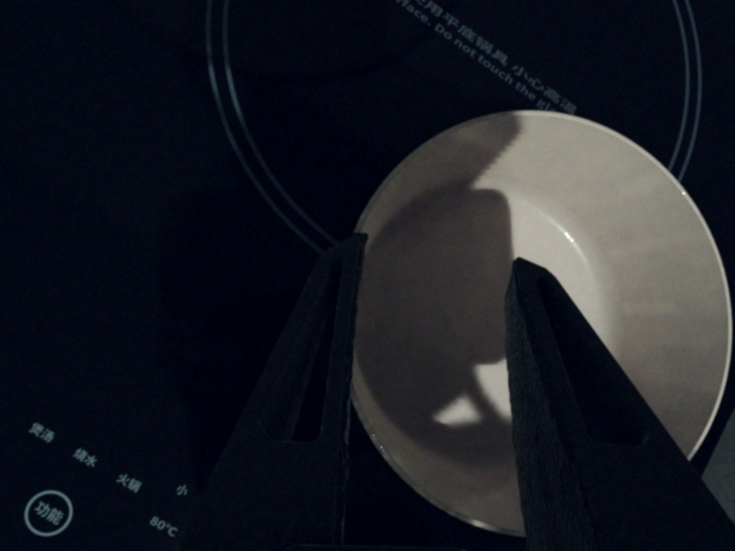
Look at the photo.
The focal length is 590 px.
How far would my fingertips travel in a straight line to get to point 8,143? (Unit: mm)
I estimate 144 mm.

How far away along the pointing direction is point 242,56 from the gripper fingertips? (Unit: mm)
Something like 108 mm.

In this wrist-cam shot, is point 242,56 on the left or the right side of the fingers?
It's left for point 242,56.

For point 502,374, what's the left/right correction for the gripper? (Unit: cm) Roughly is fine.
4 cm right to line up with point 502,374.

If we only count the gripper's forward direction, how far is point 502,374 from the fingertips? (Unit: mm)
46 mm forward.

